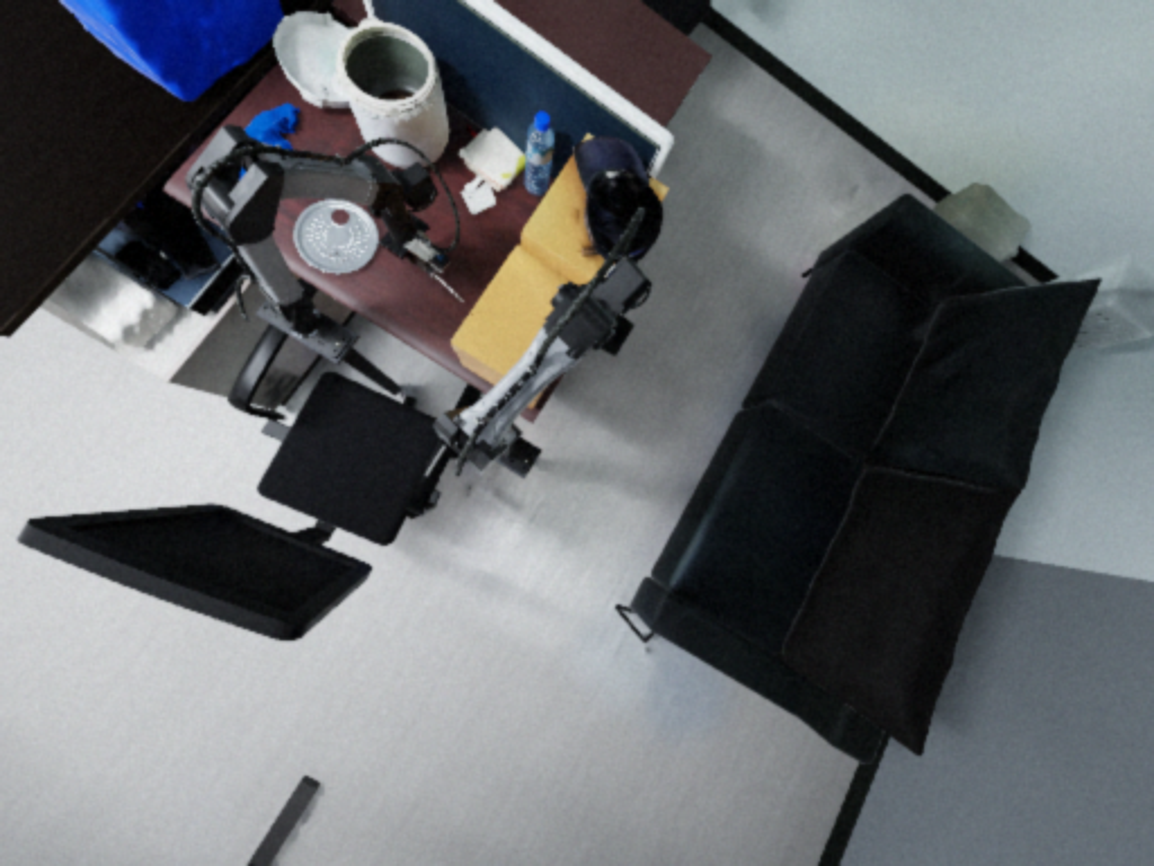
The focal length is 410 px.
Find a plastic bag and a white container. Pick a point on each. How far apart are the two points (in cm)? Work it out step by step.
Plastic bag: pixel (109, 303), depth ≈ 97.9 cm
White container: pixel (375, 68), depth ≈ 94.9 cm
Difference across the image ≈ 85.0 cm
Depth difference = 97.9 - 94.9 = 3.0 cm
Total distance = √(difference across the image² + depth difference²) = √(85.0² + 3.0²) = 85.1 cm
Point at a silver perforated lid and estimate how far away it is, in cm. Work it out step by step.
Position in the image: (309, 224)
Edge pixels: (307, 207), (364, 264)
Apparent size = √((364 - 307)² + (264 - 207)²) = 81 px
Physical size ≈ 18.8 cm
Distance = focal length × physical size / apparent size = 410 × 18.8 / 81 = 95.2 cm
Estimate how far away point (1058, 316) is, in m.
1.324
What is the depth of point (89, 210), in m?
0.895
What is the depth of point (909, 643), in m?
1.144
